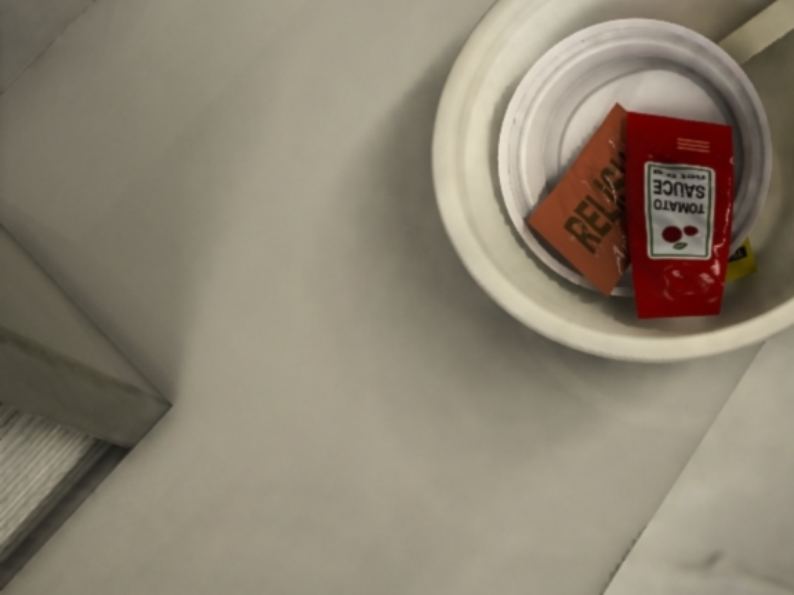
Prompt: how long is the thing, the red sachet at (685, 232)
Response: 7 cm, roughly.

Prompt: What distance separates the red sachet at (685, 232) from the camera?
Response: 38 cm.

Prompt: the red sachet at (685, 232), width
Response: Somewhere near 4 cm.

Prompt: Straight-line distance, the grey napkin holder at (46, 354) to the utensil at (776, 21)?
Response: The distance is about 26 cm.

Prompt: Guess how far the orange-brown sachet at (575, 222) is from the lens.
Response: Roughly 39 cm from the viewpoint.

Prompt: Find the distance between the grey napkin holder at (46, 354) and the camera.
Response: It's roughly 36 cm from the lens.

Prompt: What's the depth of the utensil at (776, 21) in this frame?
Response: Around 38 cm.

